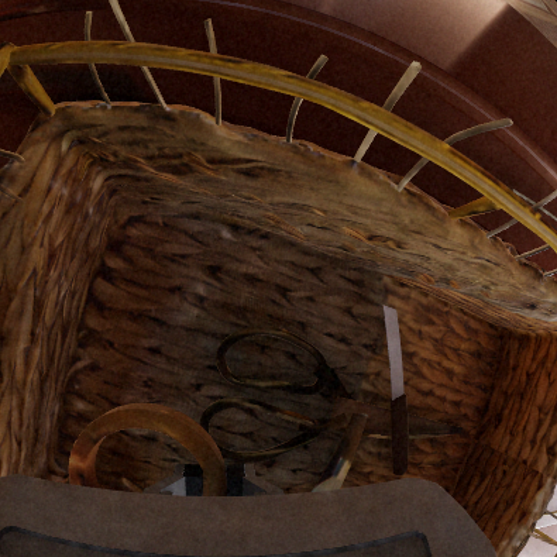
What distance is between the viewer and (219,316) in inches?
9.19

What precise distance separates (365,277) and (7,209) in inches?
9.72

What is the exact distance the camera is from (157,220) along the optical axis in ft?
0.752

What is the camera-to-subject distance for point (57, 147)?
0.122 meters

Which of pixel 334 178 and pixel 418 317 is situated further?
pixel 418 317

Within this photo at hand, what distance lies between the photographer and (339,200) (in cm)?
15.3

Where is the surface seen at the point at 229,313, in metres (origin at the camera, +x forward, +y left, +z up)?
(0.235, 0.037, -0.026)

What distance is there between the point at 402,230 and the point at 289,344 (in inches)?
4.93

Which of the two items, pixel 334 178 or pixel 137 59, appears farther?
pixel 334 178

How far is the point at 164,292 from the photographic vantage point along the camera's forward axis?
0.742ft

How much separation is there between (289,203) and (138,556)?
0.173 m

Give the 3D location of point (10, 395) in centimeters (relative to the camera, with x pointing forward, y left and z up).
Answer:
(11.9, 14.1, -5.9)

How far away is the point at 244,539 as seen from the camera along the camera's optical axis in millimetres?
77

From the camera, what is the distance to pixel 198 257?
235 millimetres

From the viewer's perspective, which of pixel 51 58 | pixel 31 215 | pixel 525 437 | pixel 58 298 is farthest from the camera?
pixel 525 437

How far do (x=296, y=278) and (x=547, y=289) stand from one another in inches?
7.24

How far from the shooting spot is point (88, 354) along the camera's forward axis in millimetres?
209
